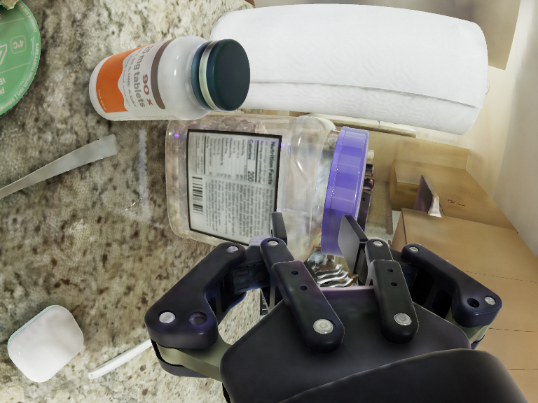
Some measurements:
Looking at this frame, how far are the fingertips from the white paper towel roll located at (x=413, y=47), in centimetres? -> 18.0 centimetres
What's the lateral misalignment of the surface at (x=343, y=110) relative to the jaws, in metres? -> Right by 0.055 metres
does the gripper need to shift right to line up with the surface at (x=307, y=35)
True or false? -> True
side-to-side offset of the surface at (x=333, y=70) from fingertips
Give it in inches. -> Right by 1.3 inches
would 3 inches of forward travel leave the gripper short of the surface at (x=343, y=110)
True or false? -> True
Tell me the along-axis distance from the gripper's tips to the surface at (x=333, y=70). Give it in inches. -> 3.8 inches
